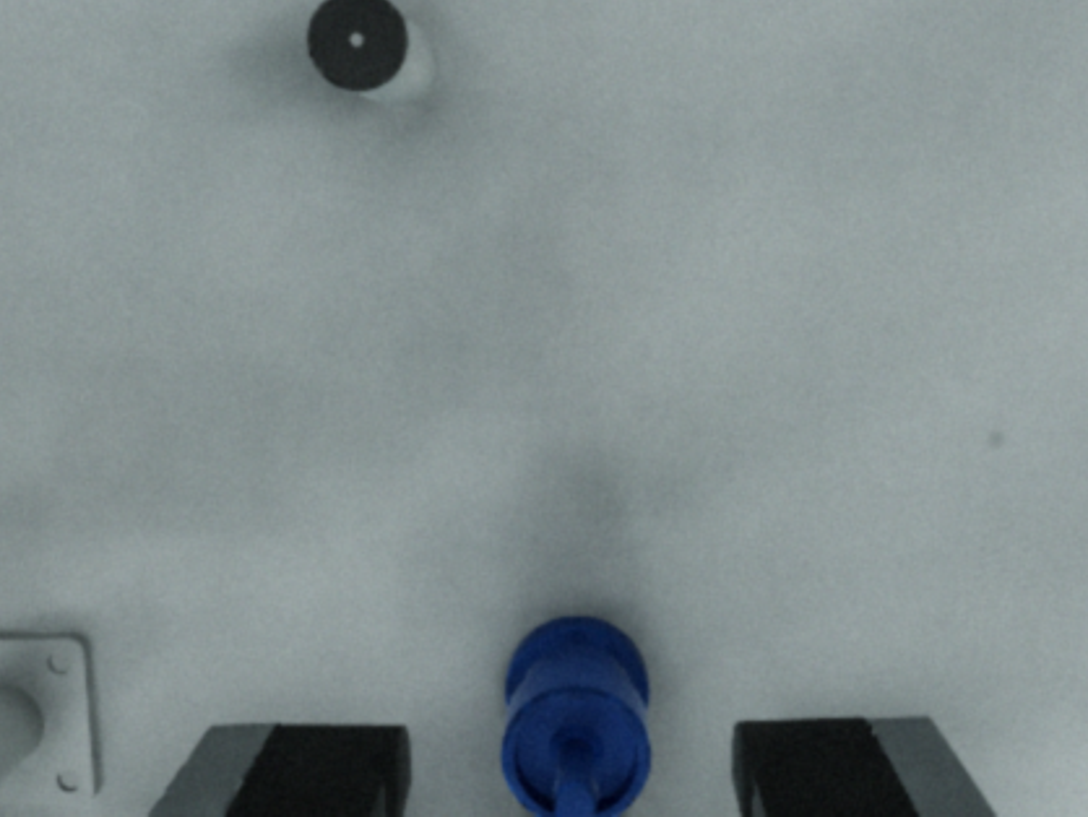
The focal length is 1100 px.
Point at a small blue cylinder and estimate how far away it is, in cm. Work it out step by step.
Position in the image: (584, 667)
Edge pixels: (505, 716), (647, 716)
Apparent size = 647 - 505 = 142 px
Actual size ≈ 1.2 cm
Depth = focal length · actual size / apparent size = 1100 · 1.2 / 142 = 9.3 cm
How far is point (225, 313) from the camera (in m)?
0.106
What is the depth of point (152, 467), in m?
0.108
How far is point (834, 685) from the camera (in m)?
0.110
